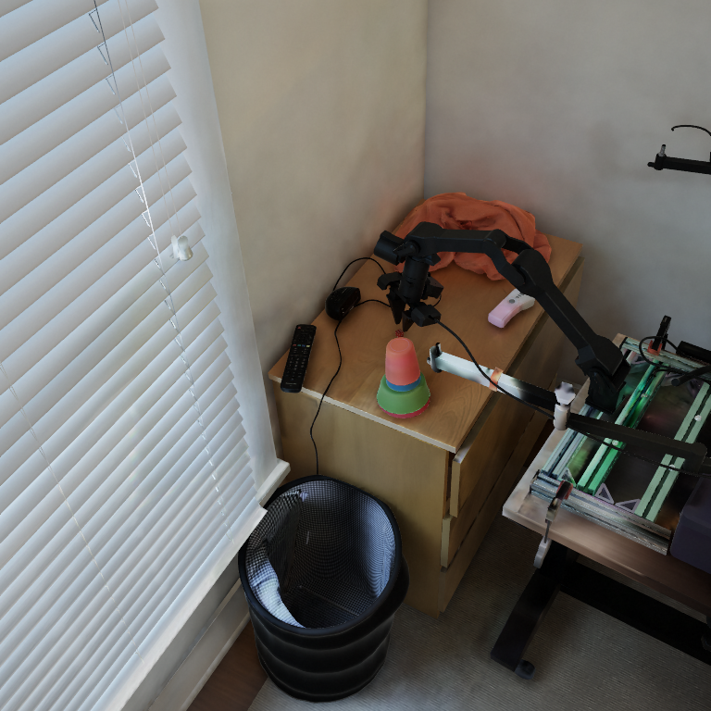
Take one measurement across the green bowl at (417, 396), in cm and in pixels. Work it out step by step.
True size: about 11.7 cm
Opposite edges: (376, 395), (429, 391)
Size in pixels = sqrt((429 - 376)^2 + (395 - 391)^2) = 53 px
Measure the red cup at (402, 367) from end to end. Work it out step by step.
True size: about 10.6 cm
Opposite edges: (402, 336), (402, 386)
Size in pixels = 386 - 336 = 50 px
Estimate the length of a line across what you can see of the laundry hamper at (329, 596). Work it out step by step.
True size: about 57.6 cm
Opposite edges: (301, 477), (353, 695)
Size in pixels = sqrt((353 - 301)^2 + (695 - 477)^2) = 224 px
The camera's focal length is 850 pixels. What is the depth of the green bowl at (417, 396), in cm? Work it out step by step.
Depth = focal length * true size / size in pixels = 850 * 11.7 / 53 = 187.6 cm
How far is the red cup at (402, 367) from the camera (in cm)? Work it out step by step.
Depth = focal length * true size / size in pixels = 850 * 10.6 / 50 = 180.2 cm
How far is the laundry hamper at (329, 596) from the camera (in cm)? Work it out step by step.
Depth = focal length * true size / size in pixels = 850 * 57.6 / 224 = 218.6 cm
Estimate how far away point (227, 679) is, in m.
2.247
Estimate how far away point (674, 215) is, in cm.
215.5
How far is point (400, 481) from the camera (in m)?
1.990
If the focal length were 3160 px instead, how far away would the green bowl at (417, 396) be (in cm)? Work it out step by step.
Depth = focal length * true size / size in pixels = 3160 * 11.7 / 53 = 697.6 cm
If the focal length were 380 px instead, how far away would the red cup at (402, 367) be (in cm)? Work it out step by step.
Depth = focal length * true size / size in pixels = 380 * 10.6 / 50 = 80.6 cm
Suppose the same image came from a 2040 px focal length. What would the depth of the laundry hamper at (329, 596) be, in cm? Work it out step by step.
Depth = focal length * true size / size in pixels = 2040 * 57.6 / 224 = 524.6 cm
